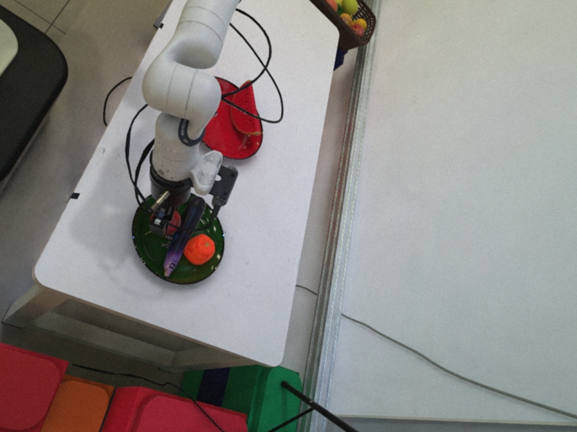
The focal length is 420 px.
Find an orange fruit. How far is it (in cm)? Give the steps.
Pixel: (195, 251)
Edge pixels: (188, 260), (210, 238)
Apparent size = sqrt((210 - 188)^2 + (260 - 238)^2) = 31 px
True size: about 6.9 cm
Depth = focal length * true size / apparent size = 420 * 6.9 / 31 = 93.5 cm
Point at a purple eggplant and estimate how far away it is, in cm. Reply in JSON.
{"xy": [174, 252], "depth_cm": 91.4}
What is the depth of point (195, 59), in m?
0.612
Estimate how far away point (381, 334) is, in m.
1.181
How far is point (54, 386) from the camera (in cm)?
81.5
